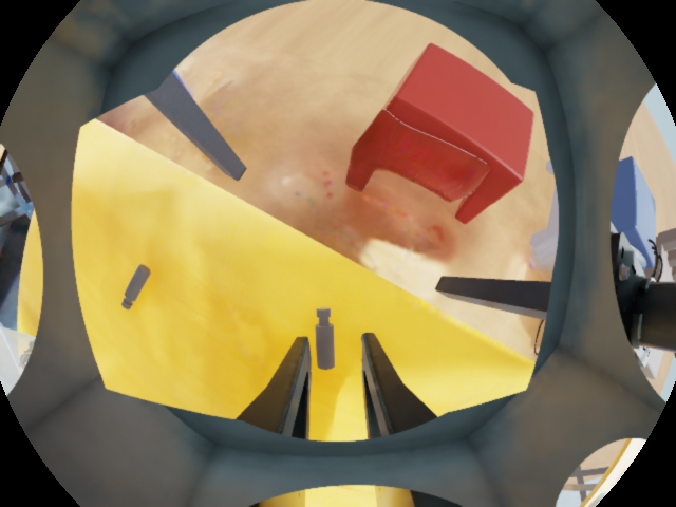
how much behind the red plastic stool @ x=435, y=101 is the spot at x=383, y=136
Answer in cm. Roughly is fine.
about 8 cm
Tell me the distance from the viewpoint to the grey sleeve @ x=325, y=338. Answer in cm. Roughly is fine.
about 10 cm
Checking: how far is the spot at x=397, y=477 from my camera right now? Answer in cm. Roughly is fine.
about 1 cm
What is the true 3D distance from the grey sleeve @ x=325, y=338 to the spot at x=594, y=214? Answer in cm. Roughly is fine.
about 10 cm
What is the true 3D distance from the spot at x=435, y=153 to the red plastic stool @ x=435, y=101? Answer in cm. Roughly is fine.
about 10 cm
